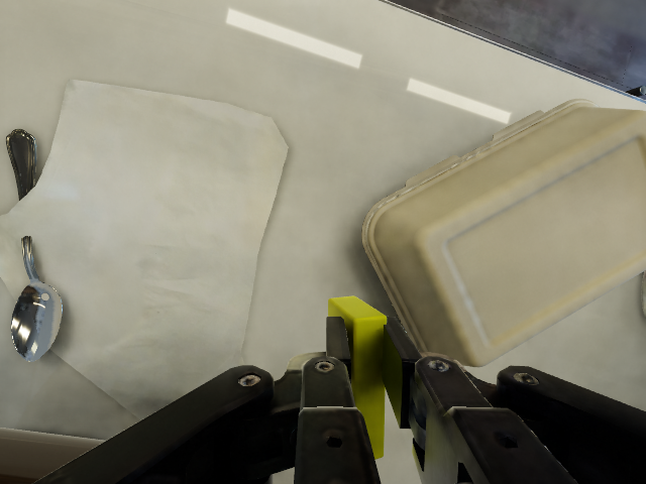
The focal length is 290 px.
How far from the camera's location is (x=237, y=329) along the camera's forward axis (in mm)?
255

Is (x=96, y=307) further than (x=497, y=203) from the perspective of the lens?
Yes

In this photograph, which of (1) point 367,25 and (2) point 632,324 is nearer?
(1) point 367,25

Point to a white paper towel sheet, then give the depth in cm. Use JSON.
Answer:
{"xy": [194, 194], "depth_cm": 23.9}

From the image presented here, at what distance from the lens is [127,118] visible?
226mm

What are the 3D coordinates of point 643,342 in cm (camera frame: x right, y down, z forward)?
(34.9, 10.9, 31.7)

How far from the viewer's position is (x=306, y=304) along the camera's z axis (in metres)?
0.26

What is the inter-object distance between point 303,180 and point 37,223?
0.664ft

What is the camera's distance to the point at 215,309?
0.25 meters

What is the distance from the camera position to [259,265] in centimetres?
25.4

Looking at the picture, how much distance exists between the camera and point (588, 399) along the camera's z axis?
62mm

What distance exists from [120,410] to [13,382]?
0.278 feet

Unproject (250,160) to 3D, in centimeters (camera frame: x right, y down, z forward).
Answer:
(-6.0, -6.7, 24.1)

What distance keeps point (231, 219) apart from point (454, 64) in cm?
23.9

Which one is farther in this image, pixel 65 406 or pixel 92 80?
pixel 65 406

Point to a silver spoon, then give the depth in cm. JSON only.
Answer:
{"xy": [34, 335], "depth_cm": 22.5}

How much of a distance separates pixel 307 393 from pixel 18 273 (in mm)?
284

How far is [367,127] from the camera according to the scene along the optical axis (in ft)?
0.83

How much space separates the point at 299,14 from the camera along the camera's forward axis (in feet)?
0.78
